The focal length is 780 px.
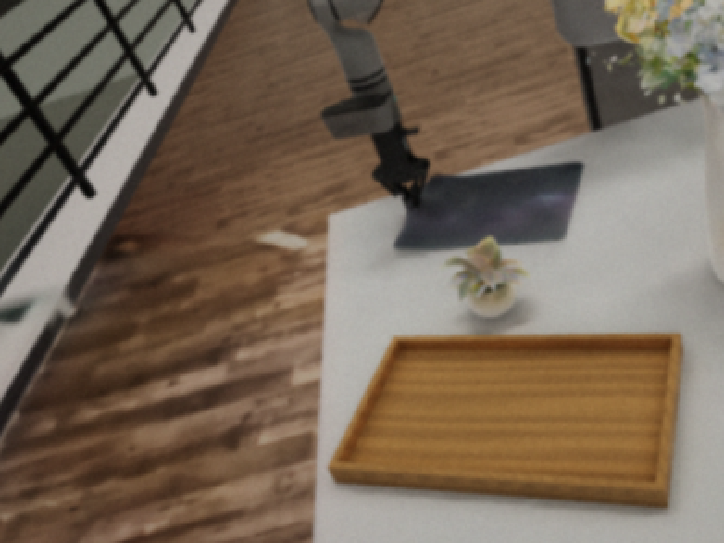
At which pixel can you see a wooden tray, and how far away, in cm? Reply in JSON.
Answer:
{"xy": [439, 479], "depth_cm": 75.4}

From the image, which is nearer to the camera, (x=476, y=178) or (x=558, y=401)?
(x=558, y=401)

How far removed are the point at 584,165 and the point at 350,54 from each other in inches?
15.63

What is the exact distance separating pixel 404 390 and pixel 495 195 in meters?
0.42

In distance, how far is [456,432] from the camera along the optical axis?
81.0 centimetres

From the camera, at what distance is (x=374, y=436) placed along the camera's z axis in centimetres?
85.0

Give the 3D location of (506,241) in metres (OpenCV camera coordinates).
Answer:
(0.203, -0.041, 1.073)

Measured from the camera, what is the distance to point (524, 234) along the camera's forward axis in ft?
3.52

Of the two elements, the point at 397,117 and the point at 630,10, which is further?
the point at 397,117

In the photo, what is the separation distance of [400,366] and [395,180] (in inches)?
13.97

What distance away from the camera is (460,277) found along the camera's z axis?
0.94 m

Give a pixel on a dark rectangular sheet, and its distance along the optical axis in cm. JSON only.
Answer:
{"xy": [452, 202], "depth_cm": 121.2}

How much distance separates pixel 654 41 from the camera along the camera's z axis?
694 millimetres

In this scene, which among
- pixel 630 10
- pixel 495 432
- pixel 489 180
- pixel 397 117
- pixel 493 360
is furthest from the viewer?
pixel 489 180

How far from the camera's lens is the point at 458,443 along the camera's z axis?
797 millimetres

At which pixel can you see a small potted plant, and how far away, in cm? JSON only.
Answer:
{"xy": [480, 275], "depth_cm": 91.8}

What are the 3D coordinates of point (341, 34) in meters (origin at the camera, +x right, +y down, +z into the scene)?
(-0.027, -0.319, 1.048)

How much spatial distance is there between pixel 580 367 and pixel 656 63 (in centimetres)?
32.4

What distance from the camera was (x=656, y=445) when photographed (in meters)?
0.70

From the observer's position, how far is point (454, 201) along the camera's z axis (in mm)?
1215
